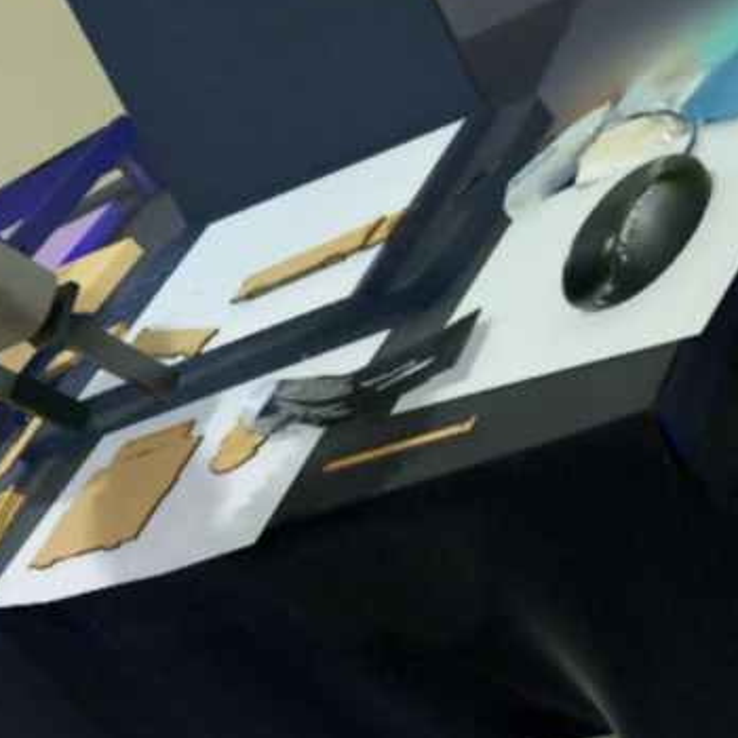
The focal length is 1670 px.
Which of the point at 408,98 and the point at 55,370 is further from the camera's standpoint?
the point at 55,370

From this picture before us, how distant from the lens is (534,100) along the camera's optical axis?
102.0 cm

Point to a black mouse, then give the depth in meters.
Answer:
(625, 232), 0.766 meters

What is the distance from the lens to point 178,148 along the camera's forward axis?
4.193ft

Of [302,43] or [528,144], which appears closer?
[528,144]

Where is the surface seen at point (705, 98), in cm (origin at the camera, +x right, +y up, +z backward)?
(17.8, 14.3, -88.0)

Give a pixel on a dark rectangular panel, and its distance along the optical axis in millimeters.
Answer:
(281,91), 1163 millimeters

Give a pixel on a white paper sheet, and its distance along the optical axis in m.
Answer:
(176, 540), 0.925 m

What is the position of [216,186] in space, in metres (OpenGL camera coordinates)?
(-0.116, 0.138, -1.267)

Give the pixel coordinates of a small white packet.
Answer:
(536, 176)

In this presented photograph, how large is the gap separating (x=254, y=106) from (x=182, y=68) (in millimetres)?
74

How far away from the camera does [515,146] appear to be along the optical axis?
3.257 ft

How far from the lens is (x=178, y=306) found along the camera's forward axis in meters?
1.16

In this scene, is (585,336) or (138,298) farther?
(138,298)

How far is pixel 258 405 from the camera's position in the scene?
0.93 meters

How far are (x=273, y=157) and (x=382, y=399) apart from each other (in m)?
0.39

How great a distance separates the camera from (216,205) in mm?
1279

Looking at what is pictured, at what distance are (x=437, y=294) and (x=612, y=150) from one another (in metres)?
0.12

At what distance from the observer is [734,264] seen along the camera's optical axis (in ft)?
2.39

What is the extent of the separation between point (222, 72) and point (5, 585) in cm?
39.5

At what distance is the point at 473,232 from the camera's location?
948 mm
